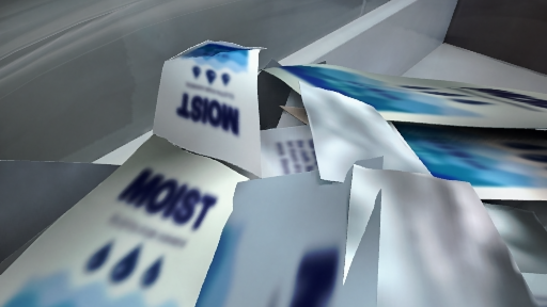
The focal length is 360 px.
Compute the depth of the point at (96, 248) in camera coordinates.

0.062 metres

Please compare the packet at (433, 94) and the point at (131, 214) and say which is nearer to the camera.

The point at (131, 214)

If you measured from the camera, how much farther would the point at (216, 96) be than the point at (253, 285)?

0.040 metres

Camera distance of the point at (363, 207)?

0.069 metres

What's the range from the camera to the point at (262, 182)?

0.079 metres

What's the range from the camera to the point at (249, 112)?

0.097 metres

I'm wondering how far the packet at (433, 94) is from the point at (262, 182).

0.067 metres

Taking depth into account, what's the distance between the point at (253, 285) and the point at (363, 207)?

0.025 metres

